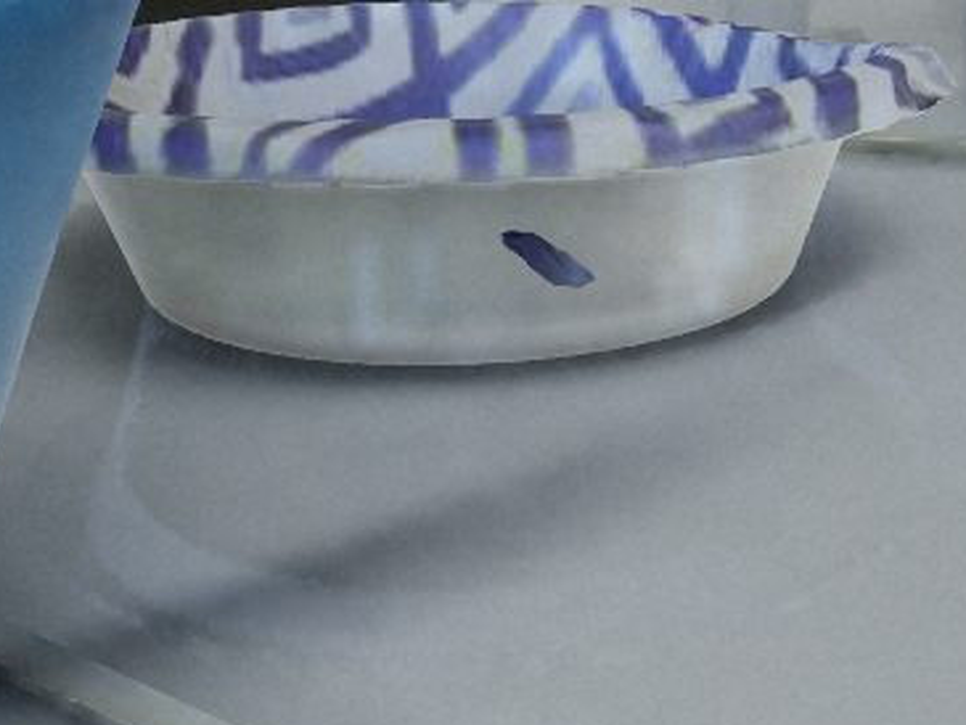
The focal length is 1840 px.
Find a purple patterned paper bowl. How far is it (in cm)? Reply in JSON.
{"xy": [604, 154], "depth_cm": 21.9}
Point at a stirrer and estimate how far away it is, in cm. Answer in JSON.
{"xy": [67, 670], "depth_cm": 16.6}
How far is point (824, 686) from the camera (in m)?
0.164
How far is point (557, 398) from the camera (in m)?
0.239
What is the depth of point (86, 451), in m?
0.227
